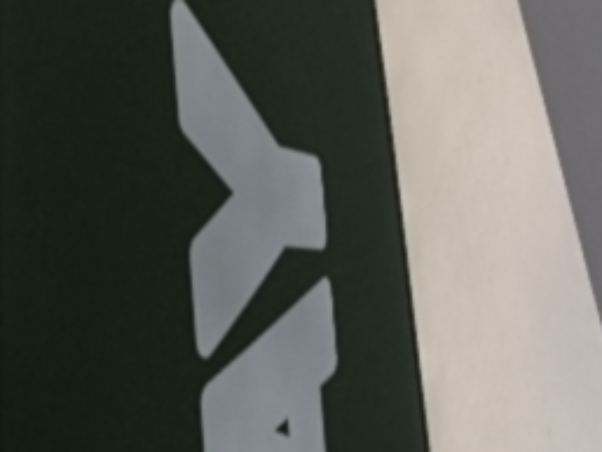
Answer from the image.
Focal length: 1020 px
Distance of pixel (125, 139) from the lens? I need it in cm. Just the number.
=> 13.4
Distance of pixel (483, 87) from the lens? I need it in cm. Just the number.
=> 30.5
Distance of pixel (366, 293) from the lens? I need it in cm. Just the number.
=> 20.7
Distance of pixel (263, 120) from the lens? I need it in cm. Just the number.
=> 17.0
Distance of pixel (338, 48) from the lens? I need it in cm. Just the number.
=> 19.8
Distance of pixel (52, 31) from the lens? I need it in cm. Just the number.
=> 12.1
